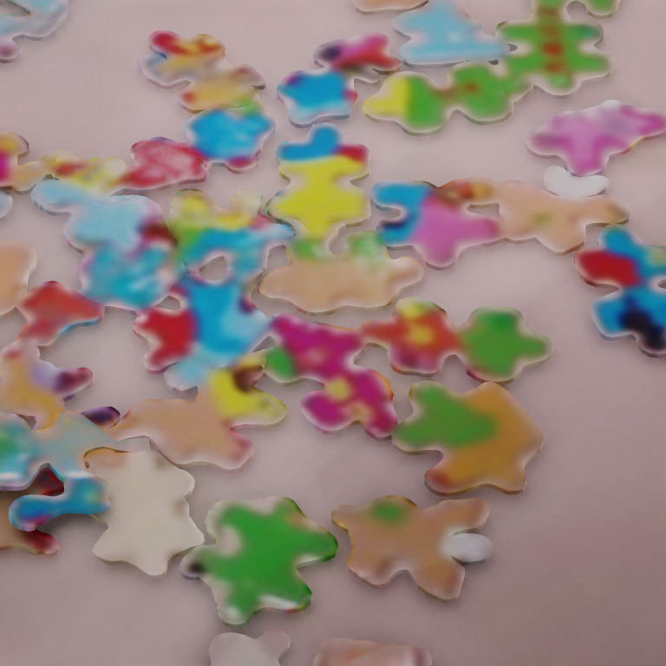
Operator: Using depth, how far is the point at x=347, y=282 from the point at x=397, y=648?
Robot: 10.1 cm.
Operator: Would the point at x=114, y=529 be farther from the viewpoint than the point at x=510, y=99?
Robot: No.
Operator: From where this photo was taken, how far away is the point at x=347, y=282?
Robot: 45.5 cm.
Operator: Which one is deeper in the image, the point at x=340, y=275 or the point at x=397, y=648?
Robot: The point at x=340, y=275.
